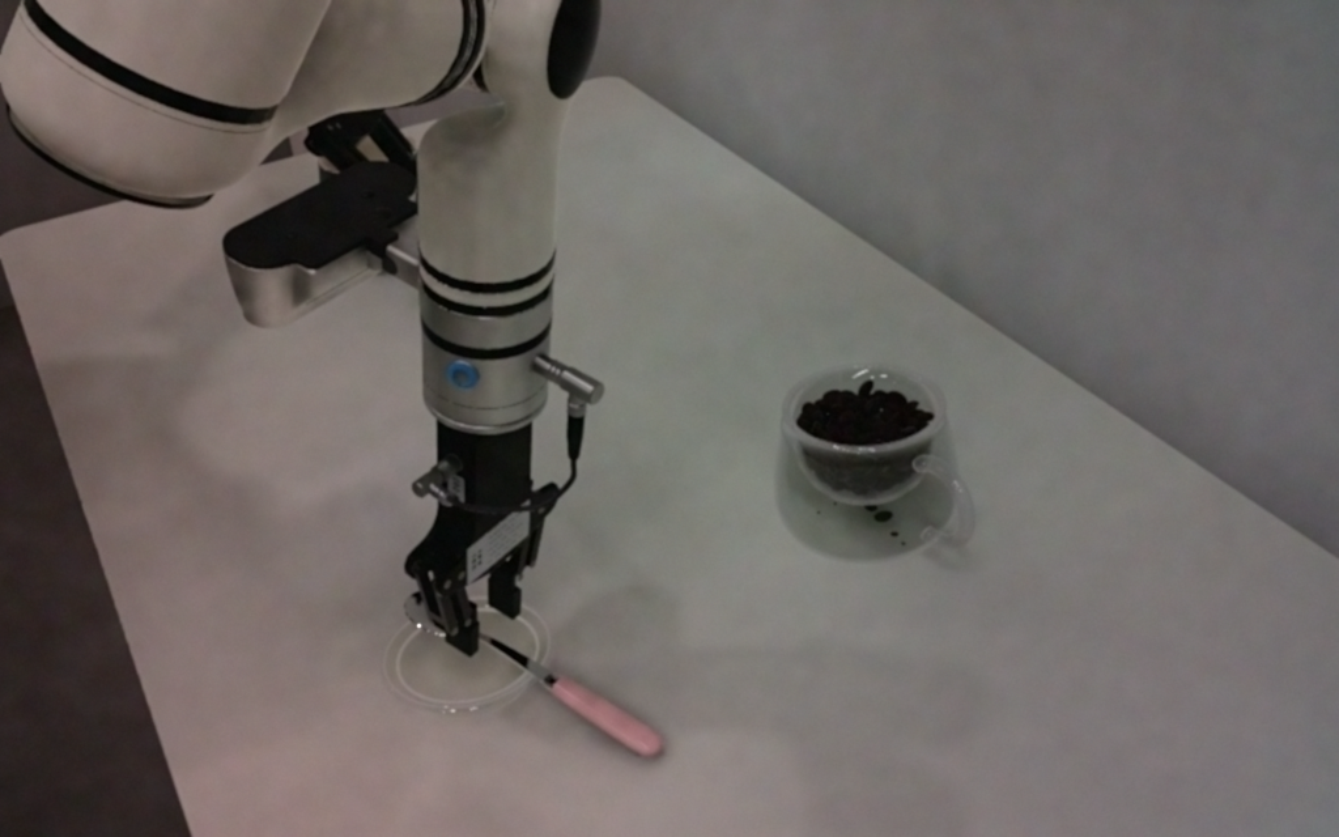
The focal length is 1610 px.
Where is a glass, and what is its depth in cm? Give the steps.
Position in the image: (844, 512)
Endpoints: (848, 363), (885, 562)
Size in pixels = √((885 - 848)² + (562 - 363)²) = 202 px
True size ≈ 12.0 cm
Depth = focal length · true size / size in pixels = 1610 · 12.0 / 202 = 95.6 cm
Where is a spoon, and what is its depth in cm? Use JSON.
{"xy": [620, 727], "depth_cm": 79.5}
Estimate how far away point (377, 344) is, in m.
1.18
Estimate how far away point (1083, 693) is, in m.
0.81
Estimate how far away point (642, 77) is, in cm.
159.8
